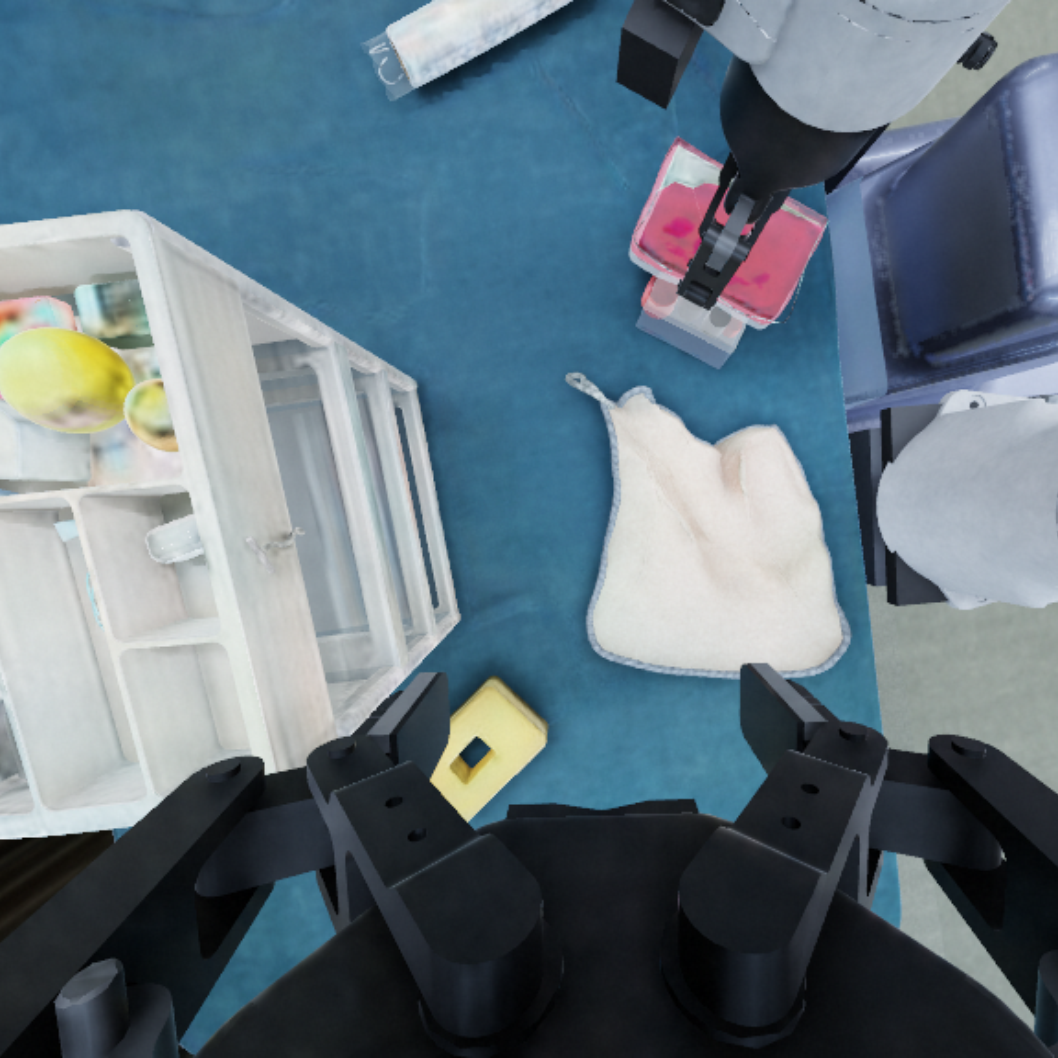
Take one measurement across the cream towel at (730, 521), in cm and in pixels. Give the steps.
Actual span ≈ 18.0 cm
Opposite edges: (606, 531), (820, 514)
Span in pixels = √((820 - 606)² + (531 - 514)²) = 215 px
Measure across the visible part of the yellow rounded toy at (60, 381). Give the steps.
Actual span ≈ 3.5 cm
Opposite edges: (46, 427), (78, 330)
Span in pixels = √((78 - 46)² + (427 - 330)²) = 102 px
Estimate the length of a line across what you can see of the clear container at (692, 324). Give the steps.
Actual span ≈ 7.8 cm
Opposite edges: (646, 301), (736, 346)
Span in pixels = √((736 - 646)² + (346 - 301)²) = 101 px
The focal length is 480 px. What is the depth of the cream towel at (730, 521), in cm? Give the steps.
Depth = focal length × actual span / span in pixels = 480 × 18.0 / 215 = 40.2 cm
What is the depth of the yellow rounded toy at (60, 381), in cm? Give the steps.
Depth = focal length × actual span / span in pixels = 480 × 3.5 / 102 = 16.5 cm
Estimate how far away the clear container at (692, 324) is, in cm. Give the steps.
Depth = focal length × actual span / span in pixels = 480 × 7.8 / 101 = 37.1 cm
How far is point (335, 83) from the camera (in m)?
0.38
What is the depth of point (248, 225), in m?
0.39
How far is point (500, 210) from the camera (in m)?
0.39
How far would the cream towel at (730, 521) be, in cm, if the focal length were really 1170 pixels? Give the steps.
Depth = focal length × actual span / span in pixels = 1170 × 18.0 / 215 = 98.0 cm
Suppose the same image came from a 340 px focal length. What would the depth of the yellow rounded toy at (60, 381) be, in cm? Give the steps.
Depth = focal length × actual span / span in pixels = 340 × 3.5 / 102 = 11.7 cm
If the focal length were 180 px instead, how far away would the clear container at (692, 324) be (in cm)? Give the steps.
Depth = focal length × actual span / span in pixels = 180 × 7.8 / 101 = 13.9 cm
